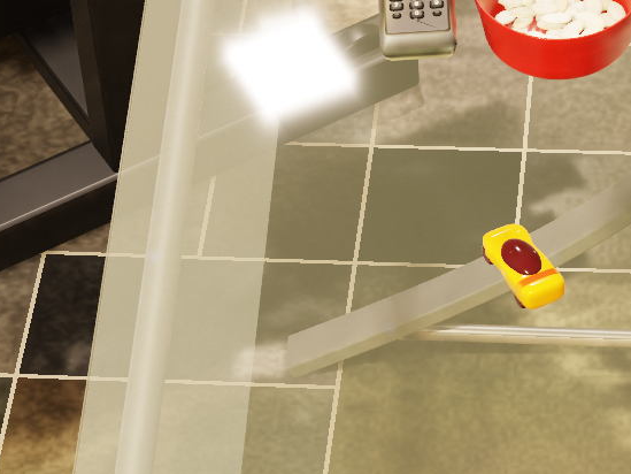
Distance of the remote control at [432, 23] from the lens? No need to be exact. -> 2.2 m
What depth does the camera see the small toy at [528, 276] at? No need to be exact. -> 2.1 m
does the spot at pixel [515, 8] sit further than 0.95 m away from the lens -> Yep
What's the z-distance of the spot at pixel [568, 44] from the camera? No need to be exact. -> 2.2 m
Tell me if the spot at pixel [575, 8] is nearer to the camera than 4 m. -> Yep
